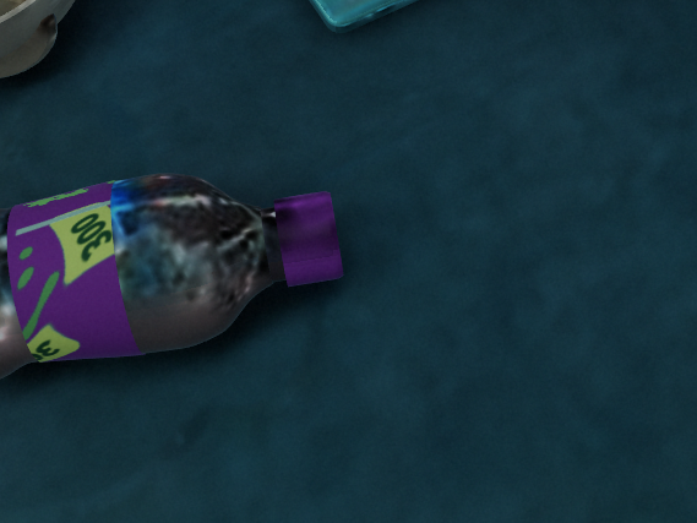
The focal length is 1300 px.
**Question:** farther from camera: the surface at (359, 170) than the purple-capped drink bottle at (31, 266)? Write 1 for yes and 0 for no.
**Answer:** 1

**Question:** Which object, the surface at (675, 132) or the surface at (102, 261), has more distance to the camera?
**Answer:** the surface at (675, 132)

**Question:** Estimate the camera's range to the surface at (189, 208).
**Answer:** 0.422 m

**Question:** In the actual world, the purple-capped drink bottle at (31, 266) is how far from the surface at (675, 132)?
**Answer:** 0.240 m

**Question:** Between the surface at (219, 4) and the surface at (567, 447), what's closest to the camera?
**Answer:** the surface at (567, 447)

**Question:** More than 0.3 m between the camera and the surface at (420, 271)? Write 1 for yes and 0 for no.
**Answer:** 1

